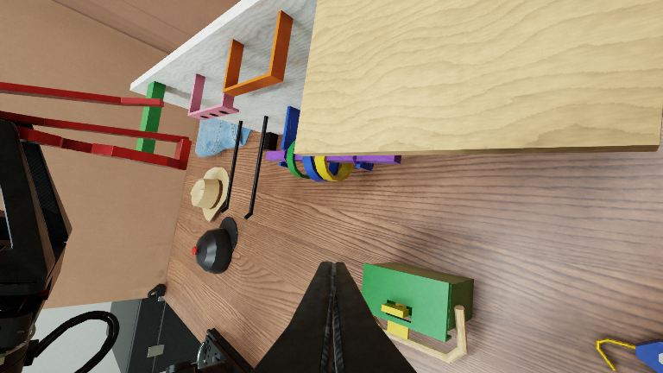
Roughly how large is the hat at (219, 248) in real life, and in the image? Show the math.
Actual size ≈ 12.5 cm
Edges: (197, 264), (238, 235)
Size in pixels = √((238 − 197)² + (264 − 235)²) = 50 px
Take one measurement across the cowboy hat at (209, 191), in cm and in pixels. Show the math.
Actual size ≈ 12.6 cm
Edges: (199, 207), (226, 169)
Size in pixels = √((226 − 199)² + (207 − 169)²) = 47 px
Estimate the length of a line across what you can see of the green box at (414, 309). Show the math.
Actual size ≈ 9.2 cm
Edges: (407, 345), (424, 268)
Size in pixels = √((424 − 407)² + (345 − 268)²) = 79 px
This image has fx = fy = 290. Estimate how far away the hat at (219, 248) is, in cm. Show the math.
Distance from the camera = focal length × actual size ÷ size in pixels = 290 × 12.5 ÷ 50 = 72.5 cm
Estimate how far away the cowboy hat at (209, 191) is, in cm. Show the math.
Distance from the camera = focal length × actual size ÷ size in pixels = 290 × 12.6 ÷ 47 = 77.7 cm
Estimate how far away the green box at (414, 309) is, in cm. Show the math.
Distance from the camera = focal length × actual size ÷ size in pixels = 290 × 9.2 ÷ 79 = 33.8 cm
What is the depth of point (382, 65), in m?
0.15
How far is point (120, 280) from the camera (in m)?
0.92
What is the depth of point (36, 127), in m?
0.76
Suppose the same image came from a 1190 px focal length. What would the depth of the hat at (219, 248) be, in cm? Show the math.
Distance from the camera = focal length × actual size ÷ size in pixels = 1190 × 12.5 ÷ 50 = 297.5 cm
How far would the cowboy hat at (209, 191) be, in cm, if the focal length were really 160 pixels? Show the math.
Distance from the camera = focal length × actual size ÷ size in pixels = 160 × 12.6 ÷ 47 = 42.9 cm
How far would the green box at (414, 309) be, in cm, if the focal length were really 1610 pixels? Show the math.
Distance from the camera = focal length × actual size ÷ size in pixels = 1610 × 9.2 ÷ 79 = 187.5 cm
